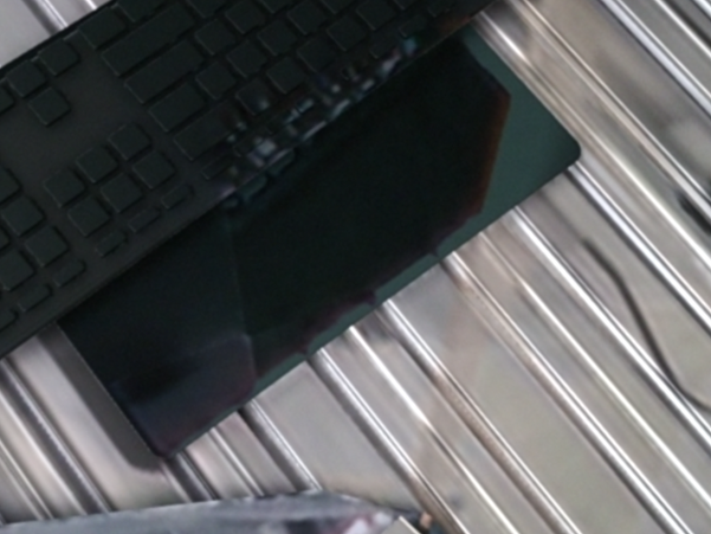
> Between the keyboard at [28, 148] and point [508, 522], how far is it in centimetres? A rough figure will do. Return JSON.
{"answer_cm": 28}
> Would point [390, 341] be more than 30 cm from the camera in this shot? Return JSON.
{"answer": true}
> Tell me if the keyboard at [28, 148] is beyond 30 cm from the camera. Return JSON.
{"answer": true}
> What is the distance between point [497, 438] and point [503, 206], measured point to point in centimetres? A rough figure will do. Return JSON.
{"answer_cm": 11}
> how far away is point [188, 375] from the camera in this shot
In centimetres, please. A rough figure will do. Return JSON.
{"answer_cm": 59}
